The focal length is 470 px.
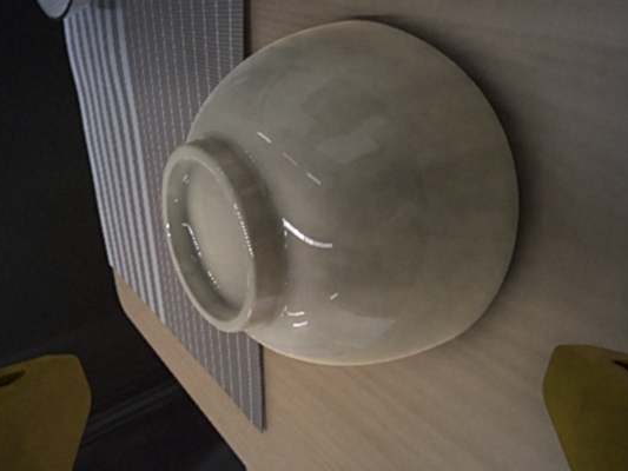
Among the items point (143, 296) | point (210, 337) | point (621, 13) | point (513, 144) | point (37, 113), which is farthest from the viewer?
point (37, 113)

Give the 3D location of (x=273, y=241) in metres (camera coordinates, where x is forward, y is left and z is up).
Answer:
(0.117, 0.010, -0.002)

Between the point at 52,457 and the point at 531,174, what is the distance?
0.126 m

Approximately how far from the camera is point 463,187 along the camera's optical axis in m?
0.117

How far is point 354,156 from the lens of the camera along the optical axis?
11.2 centimetres

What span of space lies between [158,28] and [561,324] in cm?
25.3

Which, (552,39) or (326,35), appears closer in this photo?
(552,39)

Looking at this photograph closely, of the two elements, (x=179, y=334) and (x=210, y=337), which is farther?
(x=179, y=334)

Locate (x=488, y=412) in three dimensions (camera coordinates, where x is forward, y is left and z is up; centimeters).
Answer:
(15.7, -5.8, -5.9)

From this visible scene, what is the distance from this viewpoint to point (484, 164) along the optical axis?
4.71 inches

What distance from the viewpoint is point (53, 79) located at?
1135 mm

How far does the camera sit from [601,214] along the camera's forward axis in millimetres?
115

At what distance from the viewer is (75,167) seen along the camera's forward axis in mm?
1222

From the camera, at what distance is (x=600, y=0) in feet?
0.341

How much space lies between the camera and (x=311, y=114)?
11.5 centimetres

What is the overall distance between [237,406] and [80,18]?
12.99 inches

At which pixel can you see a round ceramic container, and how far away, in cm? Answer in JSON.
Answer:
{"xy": [298, 206], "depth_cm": 11.4}

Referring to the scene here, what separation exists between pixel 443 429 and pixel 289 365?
101 mm
